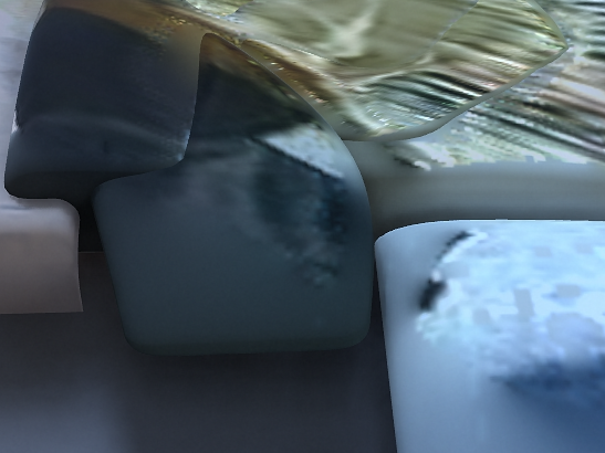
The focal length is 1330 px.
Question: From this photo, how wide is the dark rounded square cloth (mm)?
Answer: 137 mm

